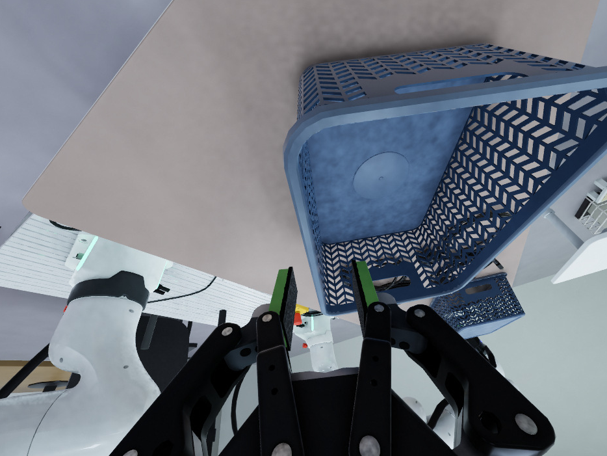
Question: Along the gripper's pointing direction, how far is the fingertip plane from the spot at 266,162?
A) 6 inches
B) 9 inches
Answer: A

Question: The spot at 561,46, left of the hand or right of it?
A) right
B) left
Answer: A

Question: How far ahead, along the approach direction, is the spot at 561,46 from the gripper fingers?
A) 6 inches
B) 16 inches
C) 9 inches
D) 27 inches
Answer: A

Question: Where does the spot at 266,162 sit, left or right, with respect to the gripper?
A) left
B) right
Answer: A

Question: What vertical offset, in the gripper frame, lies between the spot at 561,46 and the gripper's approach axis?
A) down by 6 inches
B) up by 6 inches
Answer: B

